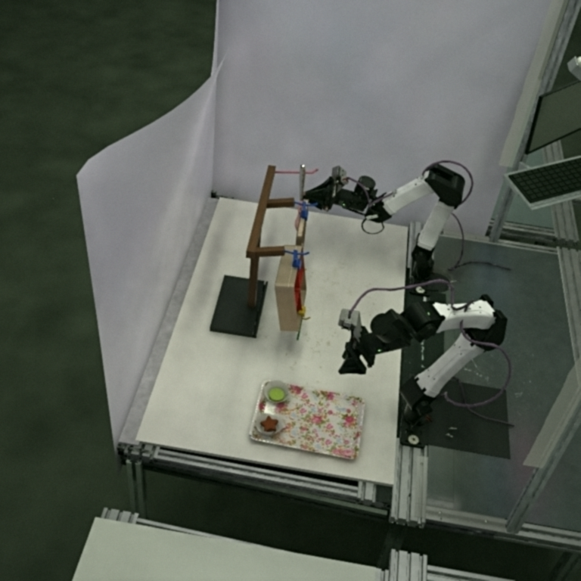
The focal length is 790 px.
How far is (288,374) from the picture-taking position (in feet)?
7.66

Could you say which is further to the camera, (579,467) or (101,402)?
(101,402)

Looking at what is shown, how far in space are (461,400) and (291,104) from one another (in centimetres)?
113.9

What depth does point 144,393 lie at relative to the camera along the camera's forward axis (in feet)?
7.35

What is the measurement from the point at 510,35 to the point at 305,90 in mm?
674

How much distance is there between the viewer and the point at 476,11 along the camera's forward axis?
7.872ft

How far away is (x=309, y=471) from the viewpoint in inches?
83.03

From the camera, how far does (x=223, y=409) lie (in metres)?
2.22

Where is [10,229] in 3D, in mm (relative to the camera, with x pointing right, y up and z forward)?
(-1357, 296, 3831)

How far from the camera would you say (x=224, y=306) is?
8.155ft

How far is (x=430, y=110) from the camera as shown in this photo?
8.619ft

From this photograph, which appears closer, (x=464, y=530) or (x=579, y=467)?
(x=464, y=530)

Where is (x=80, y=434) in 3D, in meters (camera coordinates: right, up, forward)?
(-0.803, -0.552, 3.021)

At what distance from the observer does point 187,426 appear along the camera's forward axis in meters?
2.17

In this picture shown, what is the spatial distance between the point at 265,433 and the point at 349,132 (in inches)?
44.48

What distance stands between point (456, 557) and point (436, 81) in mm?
1641

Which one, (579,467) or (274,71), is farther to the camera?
(274,71)
